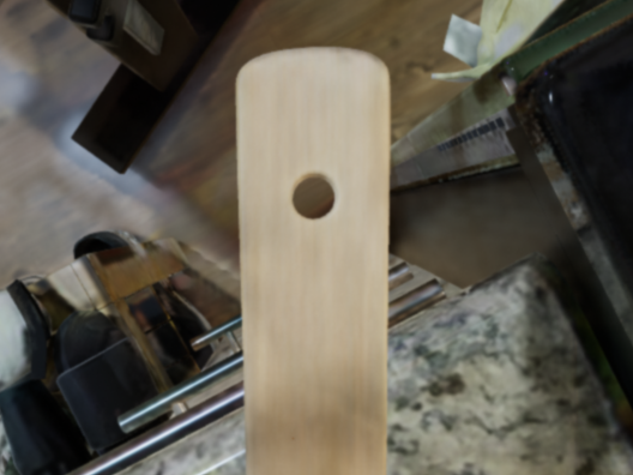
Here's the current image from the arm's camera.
quick check: pixel x=597, y=354 or the wooden cooking utensil seen at x=330, y=341 closer to cam? Answer: The wooden cooking utensil seen at x=330, y=341
What's the distance between the wooden cooking utensil seen at x=330, y=341 and pixel x=132, y=110? Answer: 92.5 cm
Compute the depth of pixel x=53, y=155 in camera coordinates. Answer: 112.7 cm
